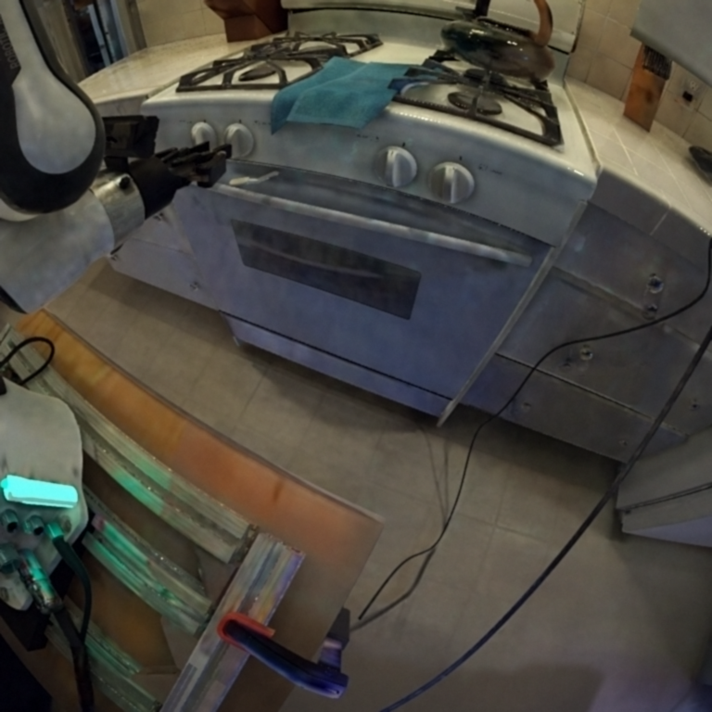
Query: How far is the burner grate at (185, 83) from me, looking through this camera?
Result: The burner grate at (185, 83) sits 0.453 metres from the camera.
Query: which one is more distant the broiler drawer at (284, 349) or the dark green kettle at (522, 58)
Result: In terms of distance to the camera, between the broiler drawer at (284, 349) and the dark green kettle at (522, 58) the larger belongs to the broiler drawer.
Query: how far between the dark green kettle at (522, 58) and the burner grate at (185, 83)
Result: The segment joining the dark green kettle at (522, 58) and the burner grate at (185, 83) has a length of 0.598 metres.
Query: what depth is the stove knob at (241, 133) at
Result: The z-distance from the camera to the stove knob at (241, 133) is 0.431 metres.
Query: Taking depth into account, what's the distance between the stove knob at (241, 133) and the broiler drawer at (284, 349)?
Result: Between the stove knob at (241, 133) and the broiler drawer at (284, 349), the distance is 0.676 metres.
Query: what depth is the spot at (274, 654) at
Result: Relative to the camera, the spot at (274, 654) sits at a depth of 0.169 metres.
